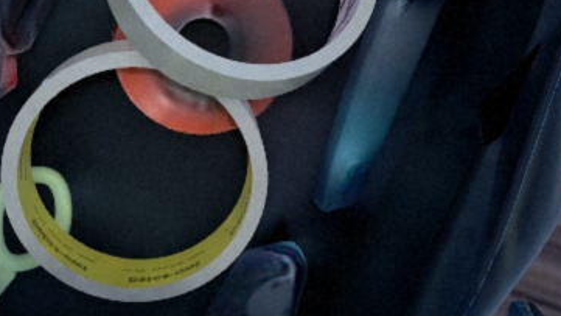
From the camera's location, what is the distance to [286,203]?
0.337 m

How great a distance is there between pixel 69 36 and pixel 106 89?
2.5cm

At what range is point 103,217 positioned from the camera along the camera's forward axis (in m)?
0.327

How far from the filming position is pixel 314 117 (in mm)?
331

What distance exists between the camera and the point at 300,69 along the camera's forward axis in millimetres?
267

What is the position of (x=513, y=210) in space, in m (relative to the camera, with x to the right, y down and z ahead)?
(0.049, 0.011, 0.172)

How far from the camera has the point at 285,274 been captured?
1.036 ft

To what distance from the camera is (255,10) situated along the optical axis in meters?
0.303

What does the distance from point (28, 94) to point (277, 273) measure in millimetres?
119

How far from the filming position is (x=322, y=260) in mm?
345

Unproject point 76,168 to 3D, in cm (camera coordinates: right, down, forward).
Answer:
(-8.1, 0.4, 32.1)

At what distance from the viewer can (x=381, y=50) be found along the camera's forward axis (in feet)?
1.017

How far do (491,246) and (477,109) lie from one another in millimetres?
62

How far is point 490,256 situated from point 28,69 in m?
0.204

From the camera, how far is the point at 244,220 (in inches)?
11.73

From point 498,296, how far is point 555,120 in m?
0.044

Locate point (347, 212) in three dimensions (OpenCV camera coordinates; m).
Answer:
(0.028, 0.022, 0.342)

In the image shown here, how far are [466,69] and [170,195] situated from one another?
12.8 cm
